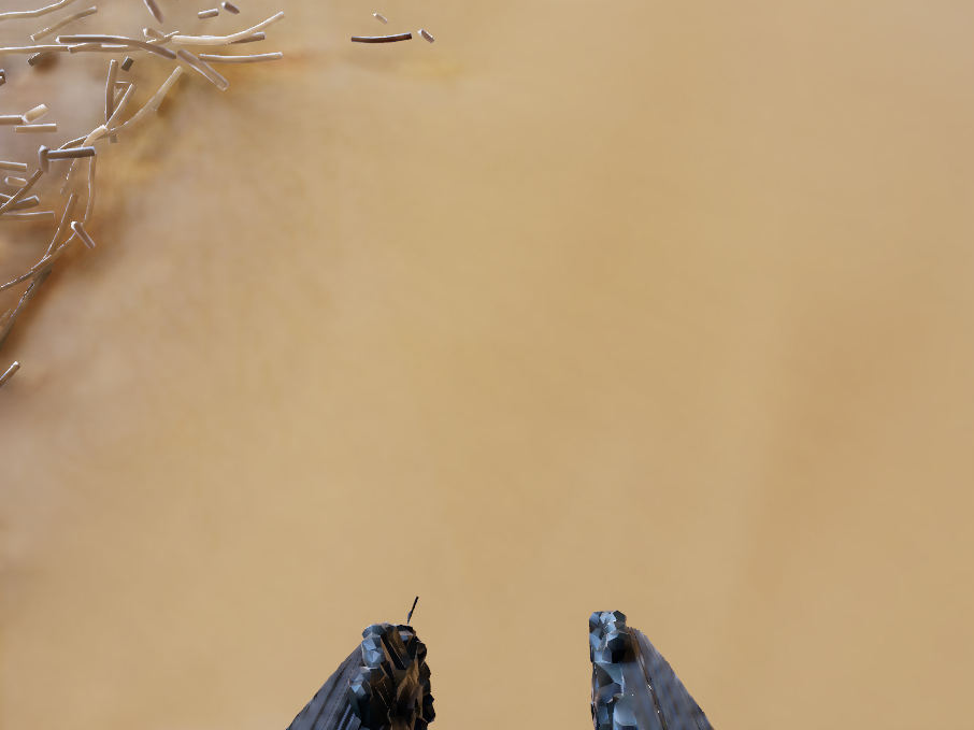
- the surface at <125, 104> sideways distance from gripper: 0.10 meters left
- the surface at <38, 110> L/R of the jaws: left
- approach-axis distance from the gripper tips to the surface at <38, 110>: 0.19 meters
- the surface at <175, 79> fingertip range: 0.26 meters
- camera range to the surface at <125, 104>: 0.27 meters
